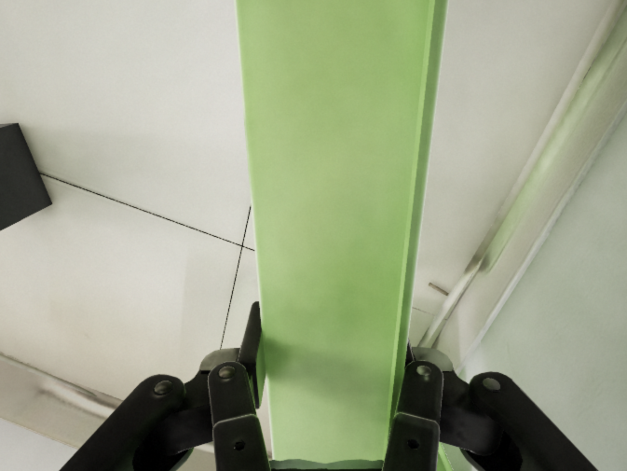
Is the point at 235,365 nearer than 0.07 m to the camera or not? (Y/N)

N

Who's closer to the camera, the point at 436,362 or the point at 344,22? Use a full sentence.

The point at 436,362 and the point at 344,22 differ in depth, and the closer of them is the point at 344,22.

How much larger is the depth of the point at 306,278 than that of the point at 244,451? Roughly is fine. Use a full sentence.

Behind the point at 244,451, at a greater camera distance, sits the point at 306,278, by 0.03 m.

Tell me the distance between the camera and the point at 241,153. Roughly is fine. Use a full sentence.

In this image, the depth of the point at 241,153 is roughly 0.51 m.

